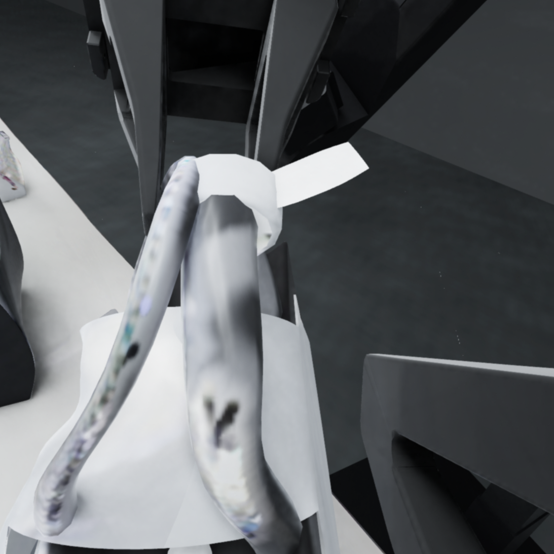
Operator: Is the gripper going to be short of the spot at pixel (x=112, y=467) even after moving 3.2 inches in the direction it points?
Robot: no
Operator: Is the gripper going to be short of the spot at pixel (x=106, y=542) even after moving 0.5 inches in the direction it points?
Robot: yes
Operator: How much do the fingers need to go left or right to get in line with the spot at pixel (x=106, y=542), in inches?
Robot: left 0.7 inches
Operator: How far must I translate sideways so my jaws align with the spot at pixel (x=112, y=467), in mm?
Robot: left 18 millimetres
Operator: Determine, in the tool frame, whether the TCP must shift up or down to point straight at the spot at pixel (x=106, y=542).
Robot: down
